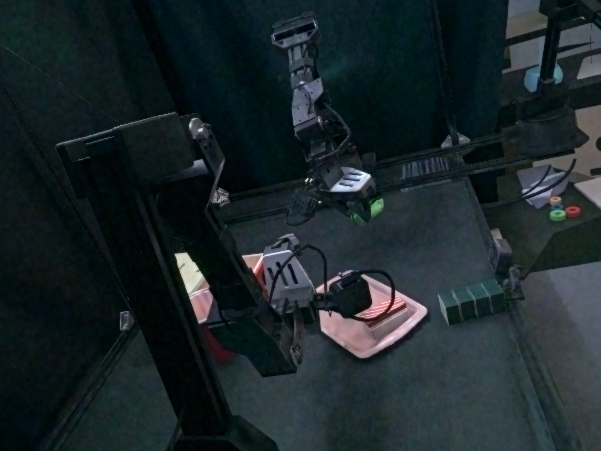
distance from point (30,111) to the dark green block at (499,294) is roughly 0.869 m
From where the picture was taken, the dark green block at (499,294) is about 0.691 m away.
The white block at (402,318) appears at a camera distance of 0.741 m.
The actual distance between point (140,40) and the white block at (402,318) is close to 1.030 m.
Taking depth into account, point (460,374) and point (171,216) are 0.453 m apart.
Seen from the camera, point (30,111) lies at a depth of 0.843 m.
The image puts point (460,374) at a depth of 0.628 m.
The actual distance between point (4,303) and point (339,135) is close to 0.816 m.
